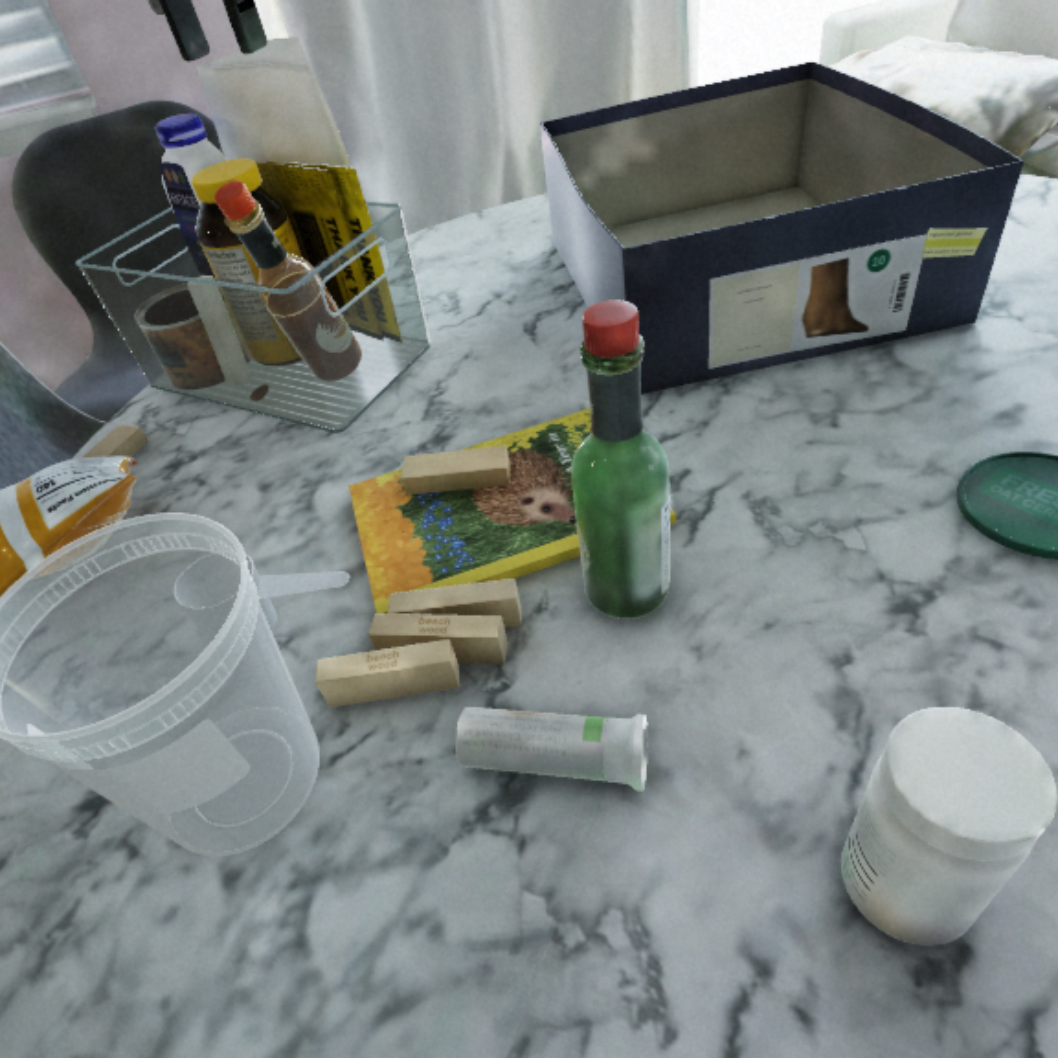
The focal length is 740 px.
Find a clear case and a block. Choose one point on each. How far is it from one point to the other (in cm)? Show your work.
Clear case: pixel (370, 344), depth ~ 60.3 cm
Block: pixel (392, 671), depth ~ 39.2 cm
Gap across the image ~ 22.9 cm
Depth gap = 60.3 - 39.2 = 21.1 cm
Distance = sqrt(gap across the image**2 + depth gap**2) = sqrt(22.9**2 + 21.1**2) = 31.1 cm
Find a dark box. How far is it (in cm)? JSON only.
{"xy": [654, 191], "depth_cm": 76.8}
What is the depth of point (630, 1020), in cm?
28.5
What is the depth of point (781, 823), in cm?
32.8
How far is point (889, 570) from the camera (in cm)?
41.5
